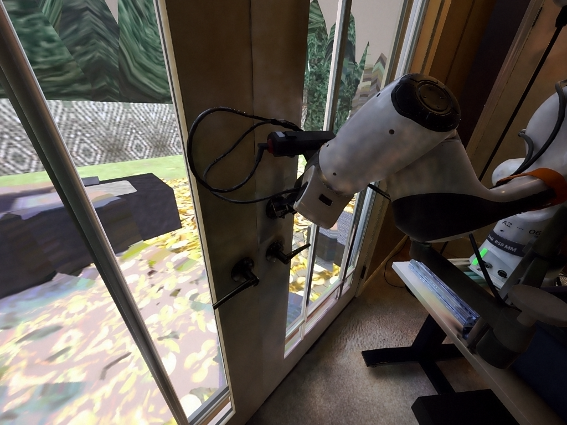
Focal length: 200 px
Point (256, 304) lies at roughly 61.0 cm from the camera.
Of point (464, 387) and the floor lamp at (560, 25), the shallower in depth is the floor lamp at (560, 25).
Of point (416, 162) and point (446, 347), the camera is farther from point (446, 347).
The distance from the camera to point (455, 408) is 81.3 cm.
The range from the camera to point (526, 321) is 22.6 cm.
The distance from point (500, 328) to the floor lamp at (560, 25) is 137.6 cm.
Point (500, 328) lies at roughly 24.2 cm from the camera.
